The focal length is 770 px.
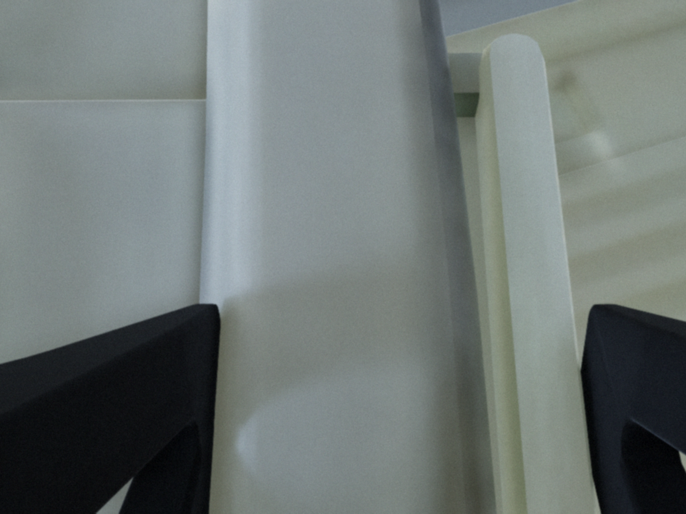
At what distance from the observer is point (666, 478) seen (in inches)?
2.92

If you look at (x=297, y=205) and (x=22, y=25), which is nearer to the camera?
(x=297, y=205)

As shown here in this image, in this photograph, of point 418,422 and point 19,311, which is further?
point 19,311

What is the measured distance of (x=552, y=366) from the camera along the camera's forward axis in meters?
0.087

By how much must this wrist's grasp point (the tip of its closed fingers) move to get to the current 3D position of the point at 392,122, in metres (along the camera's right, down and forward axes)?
(-0.001, -0.028, 0.002)

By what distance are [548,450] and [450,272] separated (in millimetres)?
22

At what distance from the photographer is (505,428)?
0.089 m

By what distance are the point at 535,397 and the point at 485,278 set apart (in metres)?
0.022

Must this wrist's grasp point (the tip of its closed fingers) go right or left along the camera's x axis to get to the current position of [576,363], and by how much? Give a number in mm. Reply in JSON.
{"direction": "right", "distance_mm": 20}

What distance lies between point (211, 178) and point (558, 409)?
52 mm

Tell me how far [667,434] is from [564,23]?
53.8 centimetres

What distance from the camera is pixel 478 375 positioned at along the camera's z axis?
0.084 m

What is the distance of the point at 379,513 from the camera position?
7.5 centimetres

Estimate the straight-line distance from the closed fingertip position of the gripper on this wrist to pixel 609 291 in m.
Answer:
0.415

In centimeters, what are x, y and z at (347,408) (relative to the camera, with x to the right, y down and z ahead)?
(0.0, 1.6, 7.9)

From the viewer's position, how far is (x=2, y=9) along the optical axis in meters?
0.131

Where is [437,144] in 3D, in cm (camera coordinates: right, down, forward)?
(1.1, -1.4, 9.2)

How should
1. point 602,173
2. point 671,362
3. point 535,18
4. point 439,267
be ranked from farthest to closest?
point 535,18
point 602,173
point 439,267
point 671,362

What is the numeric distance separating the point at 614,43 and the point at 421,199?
1.754 ft

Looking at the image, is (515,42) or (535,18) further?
(535,18)

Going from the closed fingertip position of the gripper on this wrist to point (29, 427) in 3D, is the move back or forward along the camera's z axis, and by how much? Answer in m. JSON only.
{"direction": "back", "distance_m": 0.048}

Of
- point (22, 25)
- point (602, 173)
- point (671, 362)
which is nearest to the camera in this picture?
point (671, 362)

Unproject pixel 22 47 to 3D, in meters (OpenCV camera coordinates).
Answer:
(-0.053, -0.035, 0.128)

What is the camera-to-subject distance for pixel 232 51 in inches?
3.93

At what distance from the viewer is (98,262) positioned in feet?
0.333

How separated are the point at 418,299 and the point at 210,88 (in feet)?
0.154

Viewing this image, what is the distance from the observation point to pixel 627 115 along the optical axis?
53.6 cm
